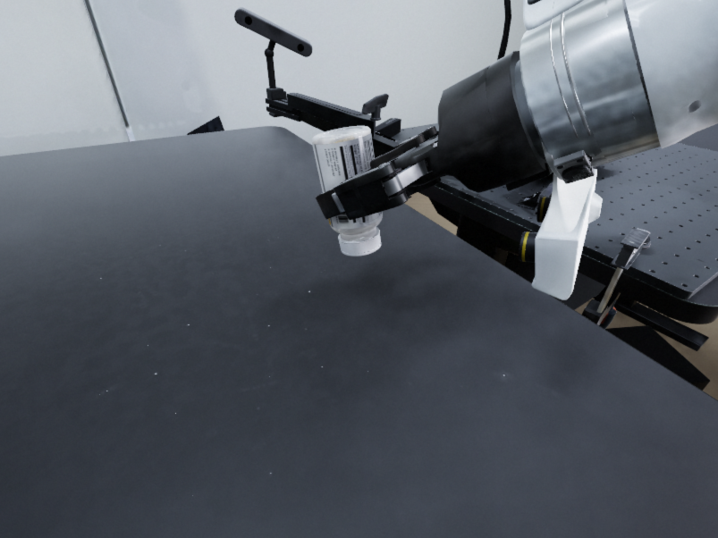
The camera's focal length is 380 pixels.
Q: Would point (164, 101) be farther from the viewpoint than point (73, 213)? (Y/N)
A: Y.
Q: need distance point (164, 101) to point (17, 262)
I need it in metres. No need to be exact.
A: 1.40
Q: between point (17, 262) and point (78, 30) which is further from camera
A: point (78, 30)
